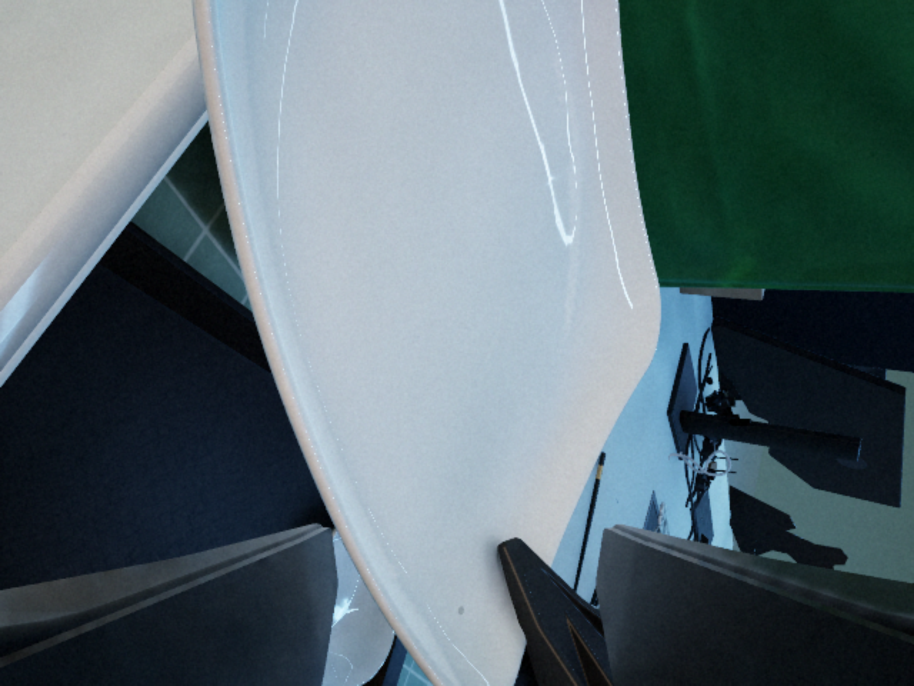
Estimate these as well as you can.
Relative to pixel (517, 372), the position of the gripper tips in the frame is lower.
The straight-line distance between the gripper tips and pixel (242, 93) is 93 mm.
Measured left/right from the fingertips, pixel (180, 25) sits 76 mm to the left.
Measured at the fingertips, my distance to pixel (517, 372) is 174 mm.
